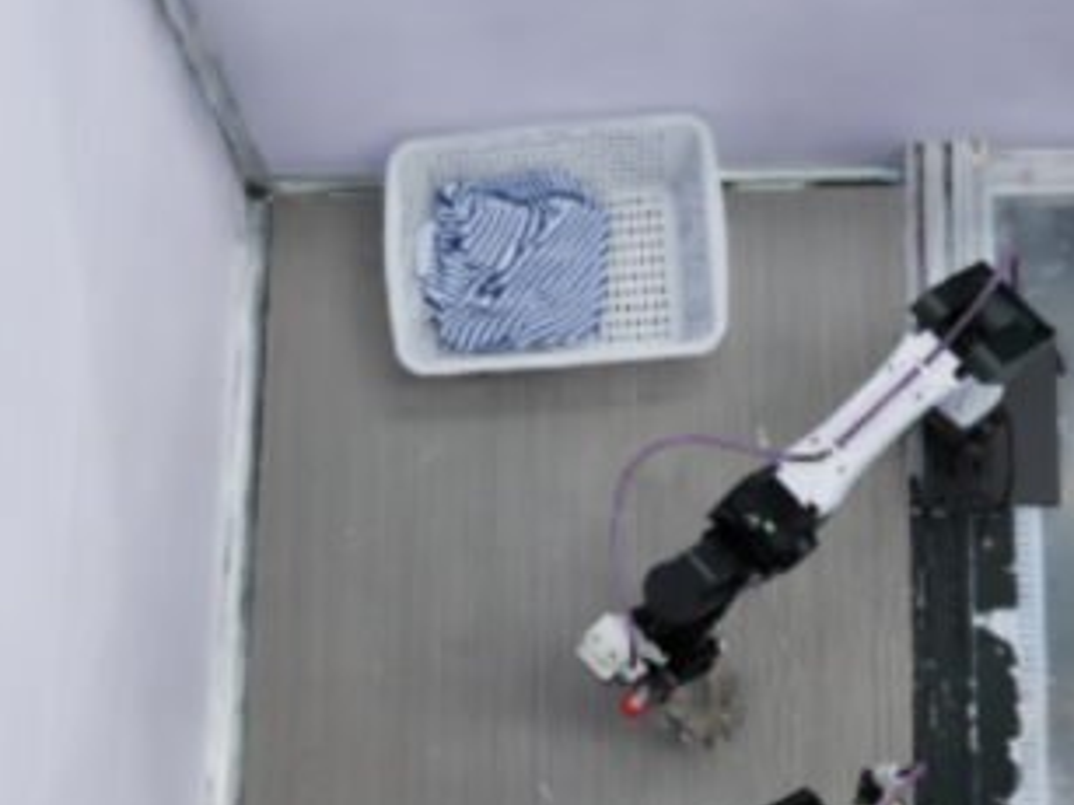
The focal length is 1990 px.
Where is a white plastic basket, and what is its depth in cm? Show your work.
Location: (669, 194)
Opposite edges: (385, 258), (723, 230)
Size in pixels = sqrt((723 - 385)^2 + (258 - 230)^2) = 339 px
True size ≈ 35.6 cm
Distance = focal length * true size / size in pixels = 1990 * 35.6 / 339 = 209.0 cm
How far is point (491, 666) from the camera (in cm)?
213.3
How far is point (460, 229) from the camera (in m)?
2.17
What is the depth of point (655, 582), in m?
1.76
